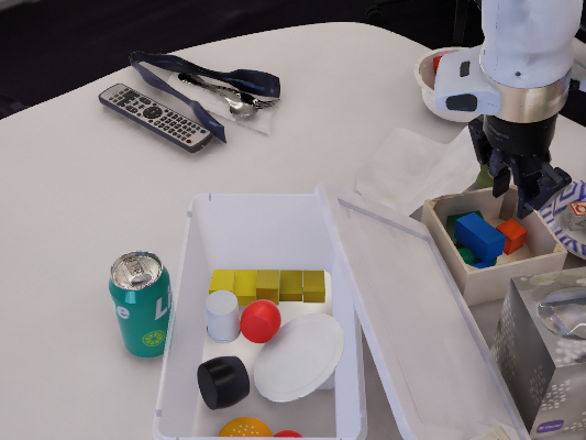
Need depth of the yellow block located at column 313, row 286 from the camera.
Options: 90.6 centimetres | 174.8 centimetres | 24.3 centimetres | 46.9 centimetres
90.6 centimetres
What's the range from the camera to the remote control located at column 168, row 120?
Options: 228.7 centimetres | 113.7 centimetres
113.7 centimetres
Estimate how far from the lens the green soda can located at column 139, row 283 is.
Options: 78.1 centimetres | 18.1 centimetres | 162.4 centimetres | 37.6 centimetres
78.1 centimetres
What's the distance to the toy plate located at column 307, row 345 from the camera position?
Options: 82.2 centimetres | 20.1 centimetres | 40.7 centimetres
82.2 centimetres
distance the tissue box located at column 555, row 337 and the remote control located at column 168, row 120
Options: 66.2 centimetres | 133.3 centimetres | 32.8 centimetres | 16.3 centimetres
66.2 centimetres
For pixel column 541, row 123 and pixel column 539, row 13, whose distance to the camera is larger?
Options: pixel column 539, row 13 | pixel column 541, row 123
pixel column 541, row 123
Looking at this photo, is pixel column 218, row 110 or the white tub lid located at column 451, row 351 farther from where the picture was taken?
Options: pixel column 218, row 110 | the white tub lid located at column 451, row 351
pixel column 218, row 110
